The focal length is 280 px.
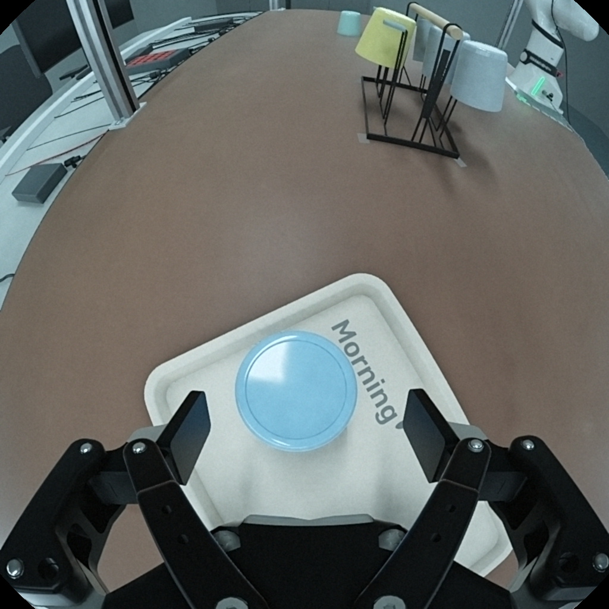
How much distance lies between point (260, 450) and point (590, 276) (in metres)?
0.478

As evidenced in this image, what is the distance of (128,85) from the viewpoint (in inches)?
12.36

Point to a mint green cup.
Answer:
(352, 25)

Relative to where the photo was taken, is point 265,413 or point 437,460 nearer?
point 437,460

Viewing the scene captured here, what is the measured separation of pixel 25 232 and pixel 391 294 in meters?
0.526

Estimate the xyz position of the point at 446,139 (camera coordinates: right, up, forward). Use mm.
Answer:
(217, 252, 337)

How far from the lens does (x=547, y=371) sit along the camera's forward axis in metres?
0.207

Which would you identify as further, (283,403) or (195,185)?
(195,185)

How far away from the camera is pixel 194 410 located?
0.098 meters

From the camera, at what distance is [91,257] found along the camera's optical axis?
24.6cm

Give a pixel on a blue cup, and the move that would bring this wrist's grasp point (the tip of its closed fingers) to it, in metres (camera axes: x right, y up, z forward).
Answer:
(289, 376), offset (-0.008, 0.010, -0.001)

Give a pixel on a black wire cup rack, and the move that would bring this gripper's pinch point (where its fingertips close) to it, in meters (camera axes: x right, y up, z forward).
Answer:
(438, 82), offset (0.151, 0.296, 0.096)

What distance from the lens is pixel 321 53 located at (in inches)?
18.67

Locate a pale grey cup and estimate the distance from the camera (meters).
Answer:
(479, 62), 0.188 meters

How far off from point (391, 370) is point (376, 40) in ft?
1.327

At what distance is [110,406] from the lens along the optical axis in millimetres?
190

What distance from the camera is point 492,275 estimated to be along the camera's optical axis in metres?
0.246

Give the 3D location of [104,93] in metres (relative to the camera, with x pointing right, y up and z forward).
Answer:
(-0.346, 0.364, 0.297)

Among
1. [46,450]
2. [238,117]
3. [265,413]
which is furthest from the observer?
[238,117]

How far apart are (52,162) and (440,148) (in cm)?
68.9

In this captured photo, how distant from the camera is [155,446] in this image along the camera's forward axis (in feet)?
0.226
